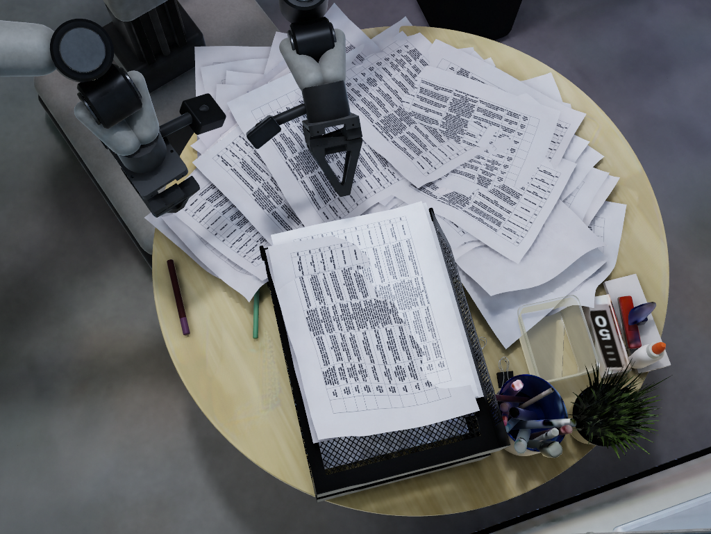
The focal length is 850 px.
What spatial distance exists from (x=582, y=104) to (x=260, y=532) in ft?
3.168

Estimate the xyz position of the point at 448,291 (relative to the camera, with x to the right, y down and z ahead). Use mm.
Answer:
(126, 33, 1141)

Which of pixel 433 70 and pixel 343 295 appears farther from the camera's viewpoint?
pixel 433 70

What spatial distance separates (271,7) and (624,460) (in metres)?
1.249

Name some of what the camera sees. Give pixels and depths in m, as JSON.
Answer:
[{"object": "printed sheet", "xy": [419, 142], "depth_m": 1.334}, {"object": "clear plastic box", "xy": [544, 351], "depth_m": 1.261}]

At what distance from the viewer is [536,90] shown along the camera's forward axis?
4.575 feet

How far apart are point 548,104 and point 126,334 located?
93.3cm

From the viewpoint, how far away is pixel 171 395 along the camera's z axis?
5.480 feet

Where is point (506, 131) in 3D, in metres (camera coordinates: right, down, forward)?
(0.242, -0.217, 1.358)

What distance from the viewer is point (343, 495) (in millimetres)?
1179

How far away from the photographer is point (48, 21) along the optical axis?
1927mm

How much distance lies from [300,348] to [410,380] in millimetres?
149

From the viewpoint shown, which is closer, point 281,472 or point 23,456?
point 281,472

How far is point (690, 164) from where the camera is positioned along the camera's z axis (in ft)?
6.081

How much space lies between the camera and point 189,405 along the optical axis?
1665 mm

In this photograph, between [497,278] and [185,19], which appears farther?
[185,19]

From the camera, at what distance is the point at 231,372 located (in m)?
1.241

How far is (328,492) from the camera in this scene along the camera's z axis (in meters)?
1.015
